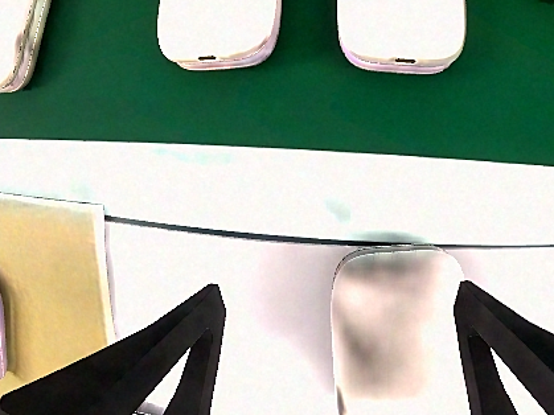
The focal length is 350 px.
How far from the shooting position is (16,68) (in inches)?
6.66

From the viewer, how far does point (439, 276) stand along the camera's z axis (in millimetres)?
119

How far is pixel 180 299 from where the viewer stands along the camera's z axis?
182 millimetres

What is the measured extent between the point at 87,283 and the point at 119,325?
0.03m

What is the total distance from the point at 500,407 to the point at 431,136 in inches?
4.84

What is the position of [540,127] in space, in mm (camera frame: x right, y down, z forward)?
(135, -39, 141)

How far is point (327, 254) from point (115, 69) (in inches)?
6.23

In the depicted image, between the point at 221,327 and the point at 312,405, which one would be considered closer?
the point at 221,327

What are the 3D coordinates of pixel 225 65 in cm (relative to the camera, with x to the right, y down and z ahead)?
(-2.5, -6.4, 15.0)

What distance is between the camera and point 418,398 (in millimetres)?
123

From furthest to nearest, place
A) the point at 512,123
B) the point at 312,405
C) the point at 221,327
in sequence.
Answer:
the point at 312,405 → the point at 512,123 → the point at 221,327

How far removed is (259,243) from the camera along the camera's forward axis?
0.17 meters

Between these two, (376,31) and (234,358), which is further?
(234,358)

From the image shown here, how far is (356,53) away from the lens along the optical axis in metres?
0.13

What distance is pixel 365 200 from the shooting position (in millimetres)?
158

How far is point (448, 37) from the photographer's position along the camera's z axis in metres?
0.11

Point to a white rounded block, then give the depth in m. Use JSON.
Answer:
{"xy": [24, 74], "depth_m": 0.178}

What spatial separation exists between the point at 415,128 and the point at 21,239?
256 millimetres
